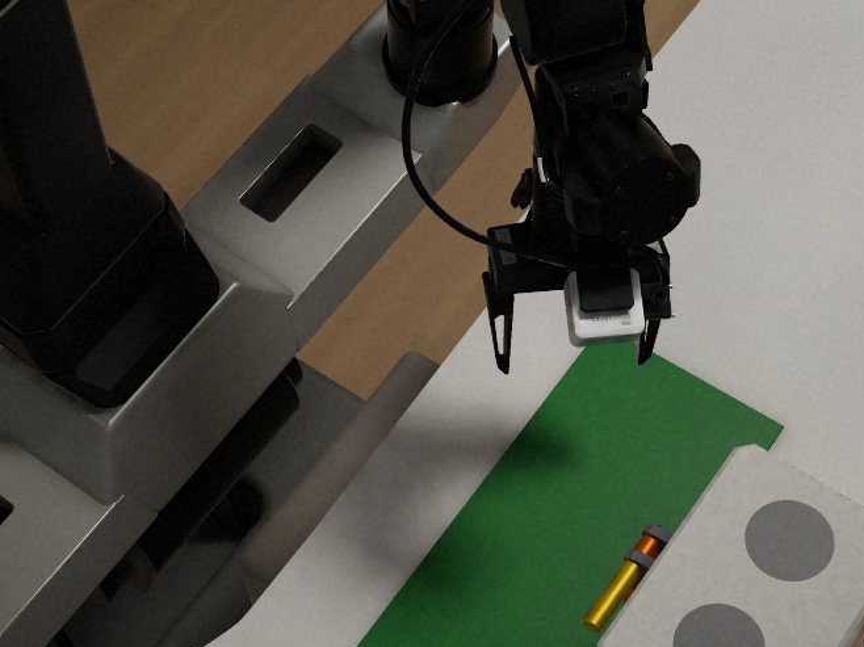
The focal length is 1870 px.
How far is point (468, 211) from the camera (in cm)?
231.6
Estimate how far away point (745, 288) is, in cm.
136.4
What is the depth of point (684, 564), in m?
1.04
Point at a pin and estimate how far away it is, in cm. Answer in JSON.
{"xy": [615, 596], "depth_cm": 105.4}
